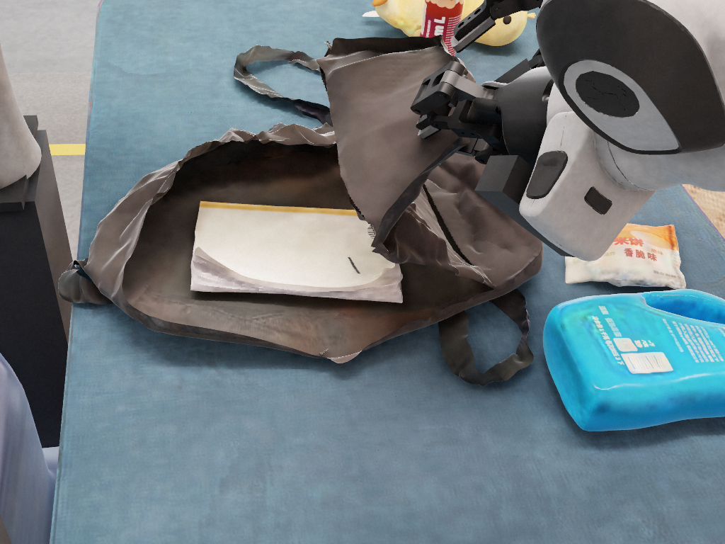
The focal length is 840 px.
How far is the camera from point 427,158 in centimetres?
67.2

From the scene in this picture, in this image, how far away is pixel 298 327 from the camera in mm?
788

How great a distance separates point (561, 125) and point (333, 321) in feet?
1.196

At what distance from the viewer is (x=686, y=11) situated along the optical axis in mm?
359

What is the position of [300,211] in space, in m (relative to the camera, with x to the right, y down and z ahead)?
(-0.067, -0.066, 0.912)

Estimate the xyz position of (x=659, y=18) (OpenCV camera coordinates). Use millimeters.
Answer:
(127, -109, 359)

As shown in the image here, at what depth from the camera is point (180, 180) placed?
948mm

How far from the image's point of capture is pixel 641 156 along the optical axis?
1.538 feet

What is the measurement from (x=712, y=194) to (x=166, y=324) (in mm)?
856

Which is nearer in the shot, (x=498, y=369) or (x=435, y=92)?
(x=435, y=92)

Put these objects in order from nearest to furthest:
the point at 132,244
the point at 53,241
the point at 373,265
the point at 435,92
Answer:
the point at 435,92
the point at 132,244
the point at 373,265
the point at 53,241

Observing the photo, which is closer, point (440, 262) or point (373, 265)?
point (440, 262)

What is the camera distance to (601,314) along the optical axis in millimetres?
760

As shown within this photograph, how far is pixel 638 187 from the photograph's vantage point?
49.7cm

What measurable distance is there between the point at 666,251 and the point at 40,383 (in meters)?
0.791

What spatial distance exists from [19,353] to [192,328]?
1.436 ft

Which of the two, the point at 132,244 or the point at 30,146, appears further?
the point at 30,146

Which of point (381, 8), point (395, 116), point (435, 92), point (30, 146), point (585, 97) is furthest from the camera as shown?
point (381, 8)

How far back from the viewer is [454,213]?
92.4cm

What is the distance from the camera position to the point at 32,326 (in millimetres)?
1028

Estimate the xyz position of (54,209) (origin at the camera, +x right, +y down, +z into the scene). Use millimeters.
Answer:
(-377, -77, 1026)

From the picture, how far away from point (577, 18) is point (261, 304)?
48.8 cm

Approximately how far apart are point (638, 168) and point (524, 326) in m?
0.350
